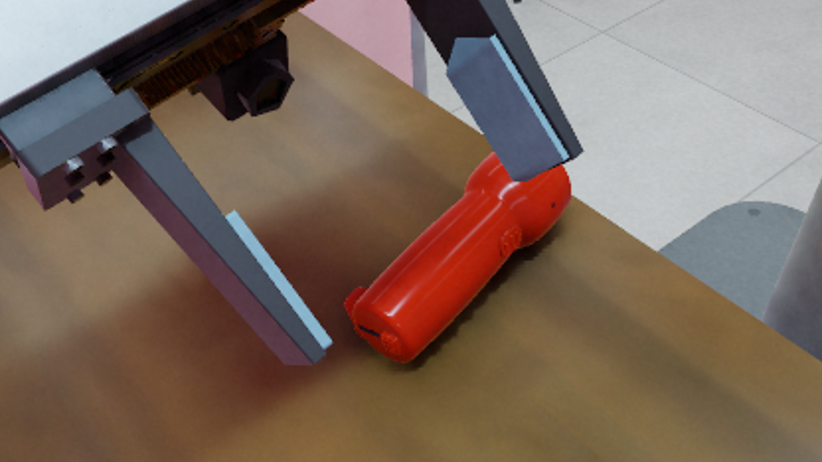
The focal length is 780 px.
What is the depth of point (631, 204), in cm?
149.4
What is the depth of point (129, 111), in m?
0.163
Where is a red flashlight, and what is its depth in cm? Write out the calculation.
Location: (382, 312)
Edge pixels: (433, 223), (489, 279)
Size in pixels = √((489 − 433)² + (279 − 223)²) = 79 px
Physical size ≈ 3.5 cm
Depth = focal length × physical size / size in pixels = 780 × 3.5 / 79 = 34.6 cm
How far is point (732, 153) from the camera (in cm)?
157.8
